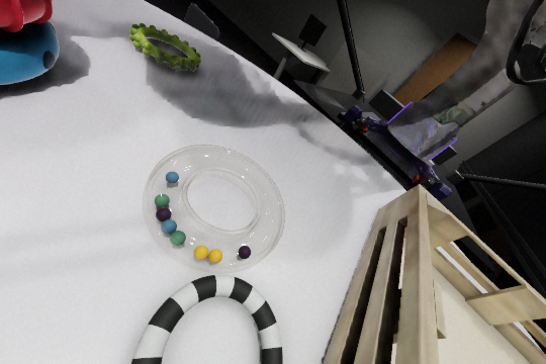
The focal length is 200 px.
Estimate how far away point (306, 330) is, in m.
0.11
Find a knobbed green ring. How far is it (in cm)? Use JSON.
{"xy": [149, 50], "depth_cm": 19.0}
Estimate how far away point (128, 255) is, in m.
0.09
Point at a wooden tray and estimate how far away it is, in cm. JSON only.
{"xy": [394, 285], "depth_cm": 11.9}
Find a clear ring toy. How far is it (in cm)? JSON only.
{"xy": [184, 229], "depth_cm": 8.8}
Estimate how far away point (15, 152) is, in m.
0.09
